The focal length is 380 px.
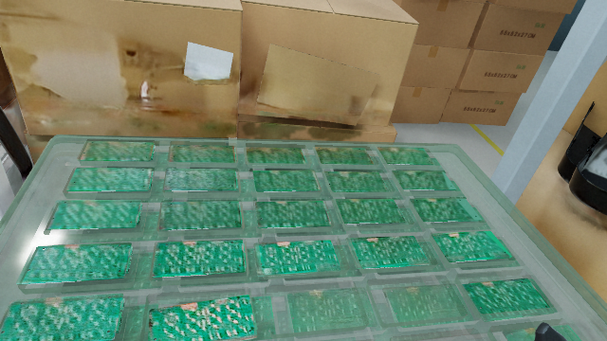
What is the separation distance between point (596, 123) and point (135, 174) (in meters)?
1.158

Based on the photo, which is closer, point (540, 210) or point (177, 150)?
point (177, 150)

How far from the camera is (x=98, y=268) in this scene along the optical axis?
38.2 cm

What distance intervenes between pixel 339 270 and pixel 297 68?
2.608ft

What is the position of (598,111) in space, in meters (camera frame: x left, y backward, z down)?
(-0.816, -1.051, -0.164)

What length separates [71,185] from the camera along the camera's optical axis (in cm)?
47.3

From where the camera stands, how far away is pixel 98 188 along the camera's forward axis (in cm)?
47.5

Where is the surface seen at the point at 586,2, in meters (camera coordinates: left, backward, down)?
(-0.360, -0.484, -0.214)

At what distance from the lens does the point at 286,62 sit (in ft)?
3.592

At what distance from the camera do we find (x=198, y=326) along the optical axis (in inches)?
13.74

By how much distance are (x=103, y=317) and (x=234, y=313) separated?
11.6 cm

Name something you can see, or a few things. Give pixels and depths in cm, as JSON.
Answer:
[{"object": "tray", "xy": [375, 312], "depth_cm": 38.8}]

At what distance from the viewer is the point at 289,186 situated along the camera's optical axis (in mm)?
539

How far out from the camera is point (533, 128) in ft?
1.849

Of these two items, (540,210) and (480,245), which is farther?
(540,210)

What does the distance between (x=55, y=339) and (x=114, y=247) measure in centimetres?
10.5

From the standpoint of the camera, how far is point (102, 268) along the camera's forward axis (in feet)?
1.256

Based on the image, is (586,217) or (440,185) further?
(586,217)
